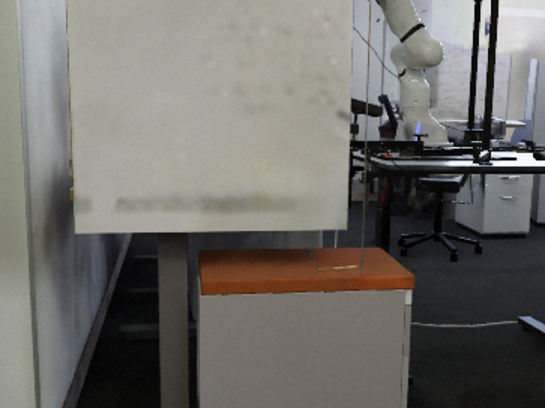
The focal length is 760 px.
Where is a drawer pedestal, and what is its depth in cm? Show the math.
Position in the image: (257, 395)
Endpoints: (197, 357), (407, 357)
Apparent size = 407 - 197 = 210 px
Real size ≈ 58.0 cm
Depth = focal length × real size / apparent size = 760 × 58.0 / 210 = 209.9 cm
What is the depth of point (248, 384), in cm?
204.9
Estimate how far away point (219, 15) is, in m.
1.94
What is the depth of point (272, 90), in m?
2.01
